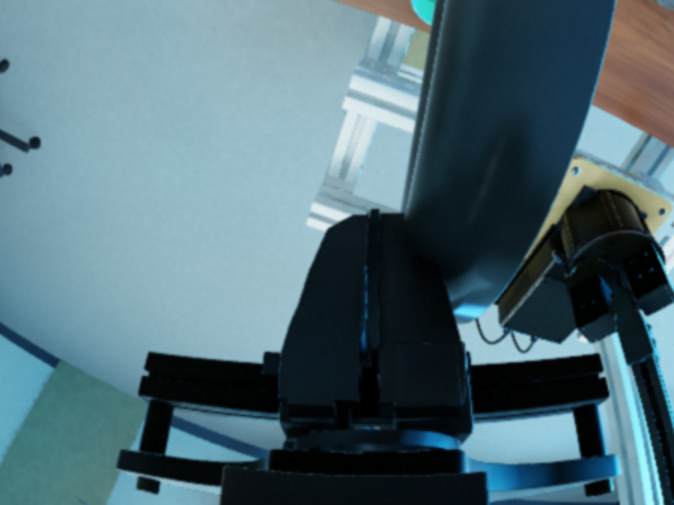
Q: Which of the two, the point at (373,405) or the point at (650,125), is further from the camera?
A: The point at (650,125).
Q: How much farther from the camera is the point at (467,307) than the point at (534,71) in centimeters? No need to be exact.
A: 5 centimetres.
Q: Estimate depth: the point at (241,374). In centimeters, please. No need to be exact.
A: 9 centimetres.
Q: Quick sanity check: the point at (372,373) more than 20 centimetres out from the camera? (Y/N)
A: N.
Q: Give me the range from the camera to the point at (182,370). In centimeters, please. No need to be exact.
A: 9 centimetres.
